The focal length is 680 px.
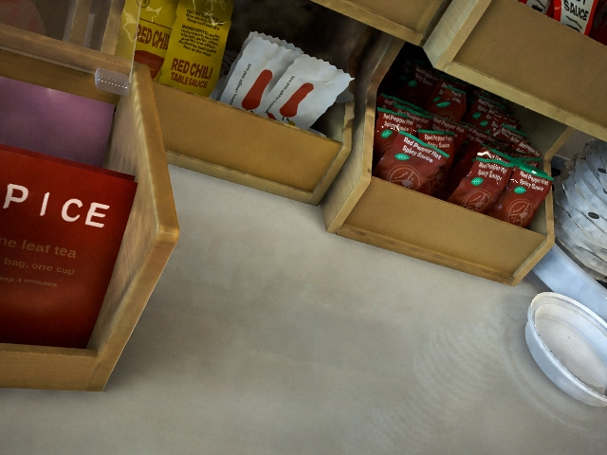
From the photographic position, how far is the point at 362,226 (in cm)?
45.6

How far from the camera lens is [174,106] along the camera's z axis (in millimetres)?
401

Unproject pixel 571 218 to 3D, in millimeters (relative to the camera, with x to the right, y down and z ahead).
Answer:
(206, -7, 523)

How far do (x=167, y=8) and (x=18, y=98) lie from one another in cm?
13.6

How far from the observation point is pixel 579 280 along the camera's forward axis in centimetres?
50.9

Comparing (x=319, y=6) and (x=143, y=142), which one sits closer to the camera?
(x=143, y=142)

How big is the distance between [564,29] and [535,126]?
0.520 ft

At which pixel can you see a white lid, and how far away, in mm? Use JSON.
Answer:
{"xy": [579, 333], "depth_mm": 507}

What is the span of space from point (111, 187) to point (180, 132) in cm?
16.2

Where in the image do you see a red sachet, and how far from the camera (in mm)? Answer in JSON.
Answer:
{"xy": [483, 173], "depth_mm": 458}

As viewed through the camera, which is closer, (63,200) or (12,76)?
(63,200)

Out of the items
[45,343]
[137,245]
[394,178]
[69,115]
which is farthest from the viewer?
[394,178]

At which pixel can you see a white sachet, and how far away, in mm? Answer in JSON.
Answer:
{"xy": [321, 85], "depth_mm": 412}

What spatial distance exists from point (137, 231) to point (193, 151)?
0.593 feet

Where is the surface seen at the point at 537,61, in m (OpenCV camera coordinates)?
(0.134, -0.095, 0.389)

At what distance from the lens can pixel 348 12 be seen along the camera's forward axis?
1.228 feet

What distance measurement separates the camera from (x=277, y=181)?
45.1 cm

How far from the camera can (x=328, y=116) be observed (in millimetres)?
470

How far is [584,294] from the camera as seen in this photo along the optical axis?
509mm

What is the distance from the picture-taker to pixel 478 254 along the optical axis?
490 mm
